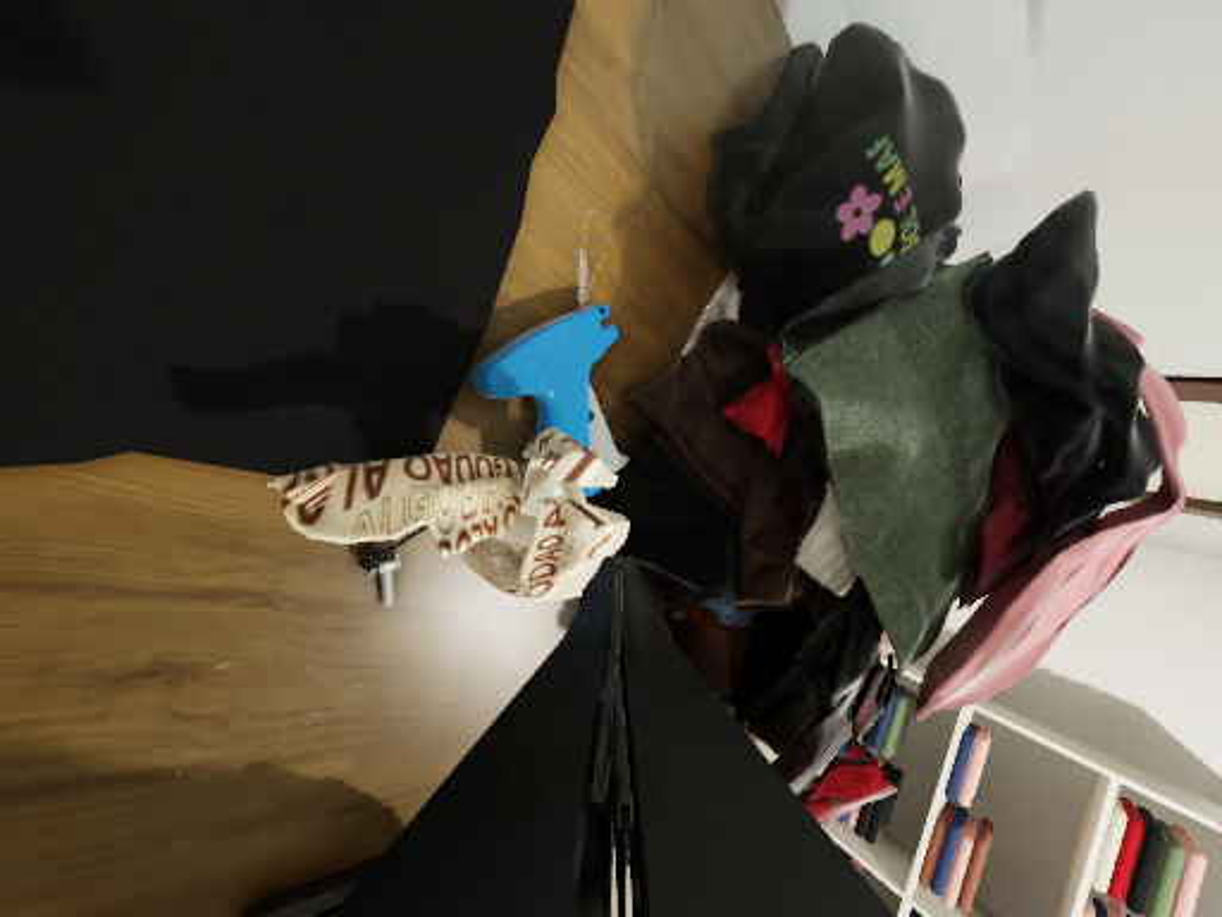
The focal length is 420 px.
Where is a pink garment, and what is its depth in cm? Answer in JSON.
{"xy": [1039, 586], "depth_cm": 24.4}
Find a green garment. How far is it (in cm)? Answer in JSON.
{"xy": [912, 476], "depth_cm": 26.6}
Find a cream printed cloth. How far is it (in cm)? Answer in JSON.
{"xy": [428, 483], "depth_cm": 18.3}
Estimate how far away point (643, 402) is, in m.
0.334
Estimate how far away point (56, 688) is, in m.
0.171
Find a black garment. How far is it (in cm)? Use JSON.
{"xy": [1048, 368], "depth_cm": 23.8}
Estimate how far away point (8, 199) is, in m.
0.139
